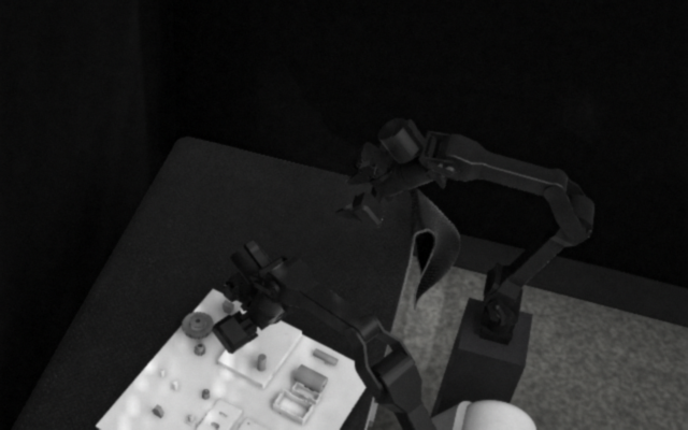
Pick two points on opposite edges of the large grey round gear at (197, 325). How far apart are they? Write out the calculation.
True size ~ 5.8 cm
Edges: (197, 311), (197, 339)
Size in the image = 339 - 311 = 28 px
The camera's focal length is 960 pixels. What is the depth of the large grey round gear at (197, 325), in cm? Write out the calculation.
Depth = focal length * true size / size in the image = 960 * 5.8 / 28 = 198.9 cm
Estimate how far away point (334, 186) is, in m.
2.243
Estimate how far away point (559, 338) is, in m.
3.008
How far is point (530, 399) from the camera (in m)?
2.839
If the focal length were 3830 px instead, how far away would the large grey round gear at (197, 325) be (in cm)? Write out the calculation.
Depth = focal length * true size / size in the image = 3830 * 5.8 / 28 = 793.4 cm
